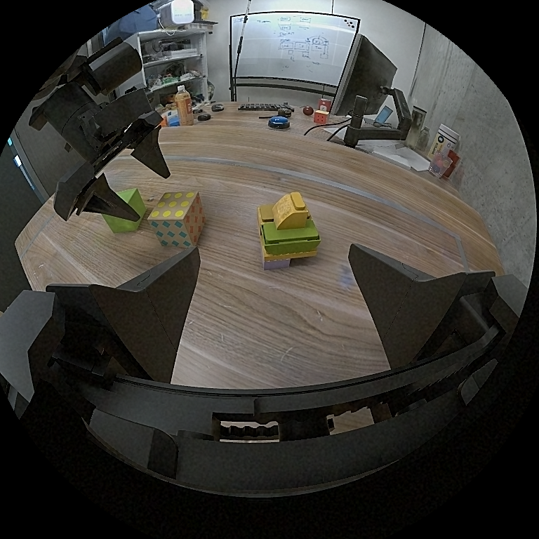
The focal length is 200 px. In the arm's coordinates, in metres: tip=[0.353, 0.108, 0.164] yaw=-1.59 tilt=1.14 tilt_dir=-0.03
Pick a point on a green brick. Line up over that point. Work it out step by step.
Green brick: pixel (305, 237)
Spot straight below the gripper: (269, 321)
Error right in the picture ≈ 0.042 m
Error up in the picture ≈ 0.074 m
Picture right, in the arm's axes = (cos(yaw), sin(yaw)) = (cos(-1.59), sin(-1.59)) = (-0.019, -1.000)
Picture up, in the arm's axes = (-sin(yaw), cos(yaw)) = (1.000, -0.019)
Move = error right · picture right + error up · picture up = 0.042 · (-0.019, -1.000) + 0.074 · (1.000, -0.019) = (0.073, -0.043) m
New position = tip + move = (0.353, 0.108) + (0.073, -0.043) = (0.426, 0.065) m
Length of the move = √(0.073² + (-0.043)²) = 0.085 m
Already lined up (within 0.02 m)? 0.085 ≥ 0.02, so no
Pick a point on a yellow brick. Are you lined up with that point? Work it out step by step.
Yellow brick: pixel (296, 210)
Spot straight below the gripper: (269, 321)
Error right in the picture ≈ 0.030 m
Error up in the picture ≈ 0.090 m
Picture right, in the arm's axes = (cos(yaw), sin(yaw)) = (cos(-1.59), sin(-1.59)) = (-0.019, -1.000)
Picture up, in the arm's axes = (-sin(yaw), cos(yaw)) = (1.000, -0.019)
Move = error right · picture right + error up · picture up = 0.030 · (-0.019, -1.000) + 0.090 · (1.000, -0.019) = (0.089, -0.032) m
New position = tip + move = (0.353, 0.108) + (0.089, -0.032) = (0.442, 0.076) m
Length of the move = √(0.089² + (-0.032)²) = 0.095 m
Lined up (within 0.02 m)? 0.095 ≥ 0.02, so no
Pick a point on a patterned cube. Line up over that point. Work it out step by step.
Patterned cube: pixel (187, 215)
Spot straight below the gripper: (269, 321)
Error right in the picture ≈ -0.097 m
Error up in the picture ≈ 0.117 m
Picture right, in the arm's axes = (cos(yaw), sin(yaw)) = (cos(-1.59), sin(-1.59)) = (-0.019, -1.000)
Picture up, in the arm's axes = (-sin(yaw), cos(yaw)) = (1.000, -0.019)
Move = error right · picture right + error up · picture up = -0.097 · (-0.019, -1.000) + 0.117 · (1.000, -0.019) = (0.119, 0.095) m
New position = tip + move = (0.353, 0.108) + (0.119, 0.095) = (0.472, 0.203) m
Length of the move = √(0.119² + 0.095²) = 0.152 m
Already lined up (within 0.02 m)? 0.152 ≥ 0.02, so no
